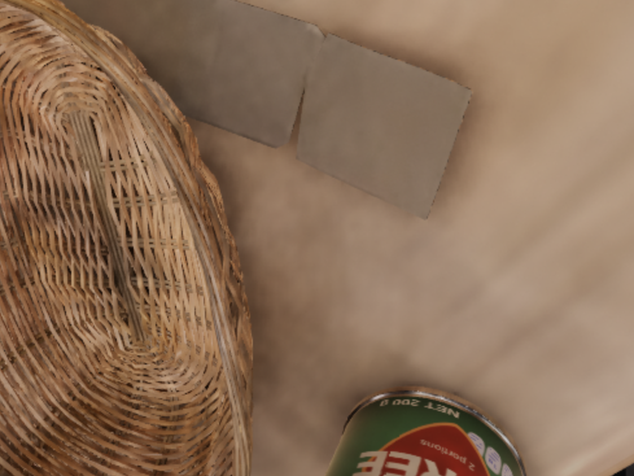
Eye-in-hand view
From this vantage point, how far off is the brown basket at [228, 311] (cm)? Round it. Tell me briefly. Roughly 22 centimetres.
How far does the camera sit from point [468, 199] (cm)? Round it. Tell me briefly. It's roughly 25 centimetres from the lens.
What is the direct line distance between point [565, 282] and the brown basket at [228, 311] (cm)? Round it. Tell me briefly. They're about 11 centimetres apart.
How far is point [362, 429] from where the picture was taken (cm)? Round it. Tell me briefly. The camera is 28 centimetres from point [362, 429].
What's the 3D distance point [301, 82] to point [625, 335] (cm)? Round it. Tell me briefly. I get 13 centimetres.
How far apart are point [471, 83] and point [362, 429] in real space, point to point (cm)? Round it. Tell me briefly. Close to 13 centimetres.
